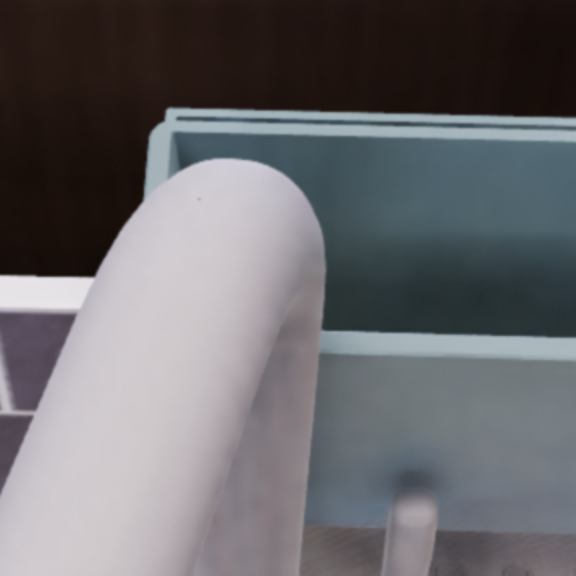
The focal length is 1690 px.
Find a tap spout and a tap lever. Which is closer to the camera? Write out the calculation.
Tap spout: pixel (157, 359), depth ≈ 20.7 cm
Tap lever: pixel (416, 543), depth ≈ 36.5 cm
Depths: 20.7 < 36.5
Answer: tap spout
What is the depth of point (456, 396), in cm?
32.9
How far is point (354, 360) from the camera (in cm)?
30.7
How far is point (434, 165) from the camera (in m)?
0.338
